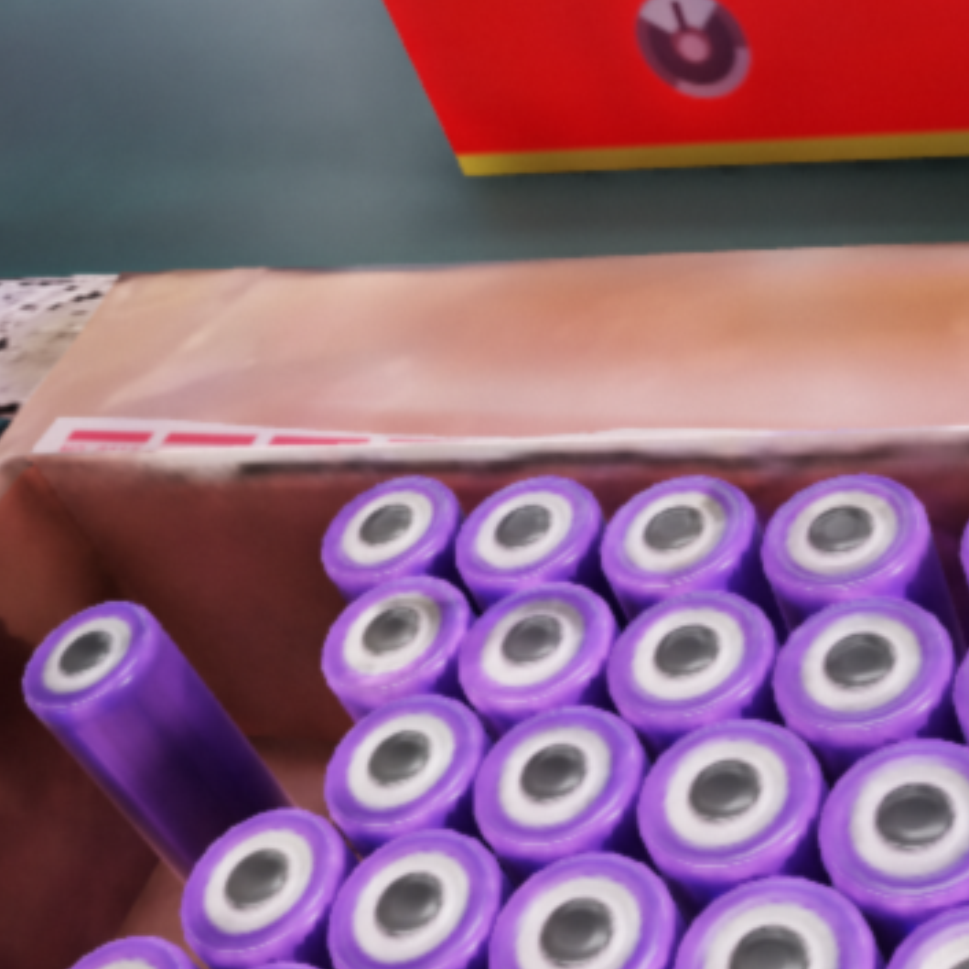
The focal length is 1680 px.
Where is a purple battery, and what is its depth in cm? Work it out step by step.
Location: (141, 764)
Edge pixels: (93, 782), (211, 692)
Apparent size = √((211 - 93)² + (782 - 692)²) = 148 px
True size ≈ 1.8 cm
Depth = focal length · true size / apparent size = 1680 · 1.8 / 148 = 20.4 cm
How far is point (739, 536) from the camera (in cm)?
18.2
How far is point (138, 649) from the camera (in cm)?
20.2
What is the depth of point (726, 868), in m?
0.151
